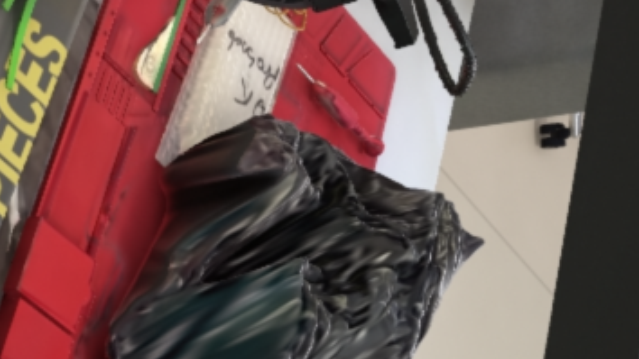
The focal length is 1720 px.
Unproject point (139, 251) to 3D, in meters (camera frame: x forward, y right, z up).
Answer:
(1.125, -0.118, -0.047)

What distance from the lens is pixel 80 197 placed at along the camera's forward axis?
1.08 m

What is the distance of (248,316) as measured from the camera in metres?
1.08

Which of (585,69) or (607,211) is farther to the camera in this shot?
(585,69)

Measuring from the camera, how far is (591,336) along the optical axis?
0.59 meters

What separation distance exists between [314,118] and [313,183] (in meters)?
0.17

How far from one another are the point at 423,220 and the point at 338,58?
0.744ft

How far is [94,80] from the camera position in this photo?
3.626ft

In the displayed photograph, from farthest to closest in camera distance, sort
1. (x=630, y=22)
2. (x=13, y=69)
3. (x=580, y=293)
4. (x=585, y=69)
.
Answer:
(x=585, y=69) > (x=13, y=69) > (x=630, y=22) > (x=580, y=293)

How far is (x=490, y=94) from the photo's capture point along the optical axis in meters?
1.69

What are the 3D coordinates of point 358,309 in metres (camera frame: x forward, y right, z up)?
(1.121, 0.025, -0.084)

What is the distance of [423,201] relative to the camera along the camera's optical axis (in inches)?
46.75

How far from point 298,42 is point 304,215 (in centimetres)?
20.9

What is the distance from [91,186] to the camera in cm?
109.1

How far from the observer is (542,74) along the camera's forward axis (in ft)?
5.37

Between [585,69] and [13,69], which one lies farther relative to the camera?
[585,69]

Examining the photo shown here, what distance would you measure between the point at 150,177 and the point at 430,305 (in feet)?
0.68
